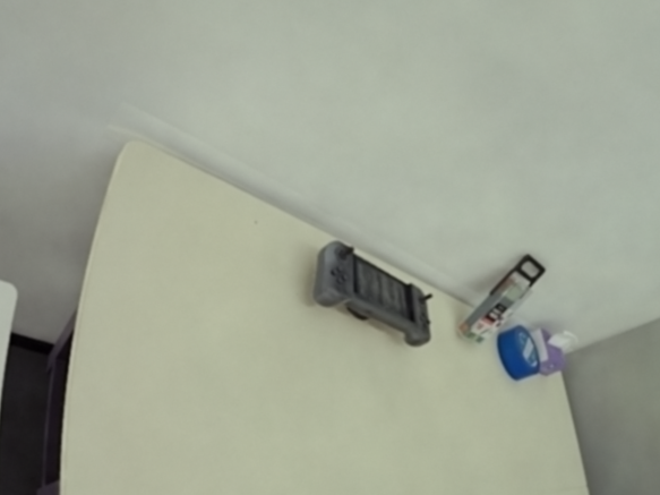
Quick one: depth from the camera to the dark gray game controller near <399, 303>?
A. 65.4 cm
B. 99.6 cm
A
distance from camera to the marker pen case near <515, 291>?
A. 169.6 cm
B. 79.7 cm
B
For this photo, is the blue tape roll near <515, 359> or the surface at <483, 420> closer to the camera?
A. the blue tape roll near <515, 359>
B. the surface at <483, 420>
B
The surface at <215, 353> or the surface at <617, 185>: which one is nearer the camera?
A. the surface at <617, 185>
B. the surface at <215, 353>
B
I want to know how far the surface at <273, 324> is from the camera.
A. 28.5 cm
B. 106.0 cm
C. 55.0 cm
C
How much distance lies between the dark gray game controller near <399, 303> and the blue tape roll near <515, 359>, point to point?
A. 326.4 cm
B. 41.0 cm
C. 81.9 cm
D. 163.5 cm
B
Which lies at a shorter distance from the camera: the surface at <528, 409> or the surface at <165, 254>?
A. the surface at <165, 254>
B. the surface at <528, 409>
A
